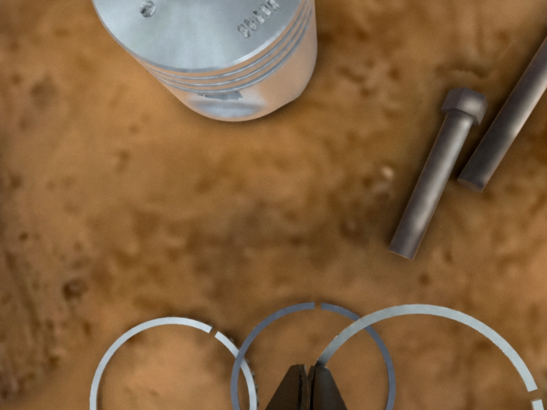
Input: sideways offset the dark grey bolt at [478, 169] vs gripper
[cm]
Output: With respect to the gripper tips, the lateral displacement of the dark grey bolt at [478, 169] is 5.1 centimetres right.
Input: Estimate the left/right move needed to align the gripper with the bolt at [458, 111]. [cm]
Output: Centering the tool tip on the bolt at [458, 111] calls for a sideways translation of 4.5 centimetres right.
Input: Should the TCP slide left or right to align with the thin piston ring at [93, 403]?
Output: To bring the tool in line with the thin piston ring at [93, 403], nudge it left.
